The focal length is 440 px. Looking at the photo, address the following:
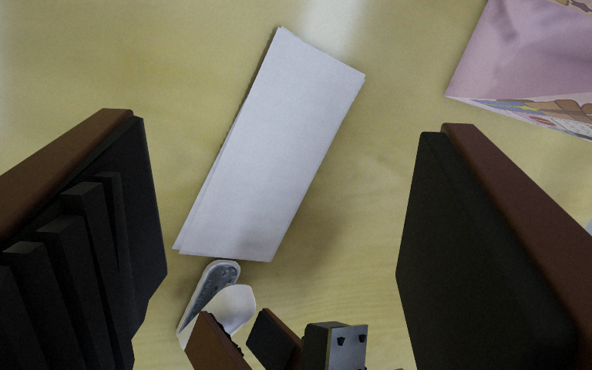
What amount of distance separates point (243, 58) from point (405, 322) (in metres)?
0.35

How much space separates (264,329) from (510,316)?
254 millimetres

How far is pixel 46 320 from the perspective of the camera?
0.120 feet

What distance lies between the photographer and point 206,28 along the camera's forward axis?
208 mm

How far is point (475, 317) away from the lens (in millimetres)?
38

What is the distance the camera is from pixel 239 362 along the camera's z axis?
0.710 feet

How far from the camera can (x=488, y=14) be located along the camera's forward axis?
0.30 metres

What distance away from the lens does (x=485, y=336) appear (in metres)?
0.04

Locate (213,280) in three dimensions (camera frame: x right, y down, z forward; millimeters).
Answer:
(-52, 60, 280)

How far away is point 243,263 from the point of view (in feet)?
0.97

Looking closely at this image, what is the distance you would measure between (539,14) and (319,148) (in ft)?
0.53

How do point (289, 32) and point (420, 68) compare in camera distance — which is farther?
point (420, 68)

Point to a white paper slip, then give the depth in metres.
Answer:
(272, 190), 0.272 metres

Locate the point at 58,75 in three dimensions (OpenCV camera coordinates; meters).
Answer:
(-0.098, -0.045, 0.184)

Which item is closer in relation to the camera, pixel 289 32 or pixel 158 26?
pixel 158 26

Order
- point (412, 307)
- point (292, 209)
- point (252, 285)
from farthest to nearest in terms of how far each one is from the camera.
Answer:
1. point (252, 285)
2. point (292, 209)
3. point (412, 307)

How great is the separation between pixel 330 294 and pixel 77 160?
1.116 ft

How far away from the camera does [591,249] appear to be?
35 millimetres
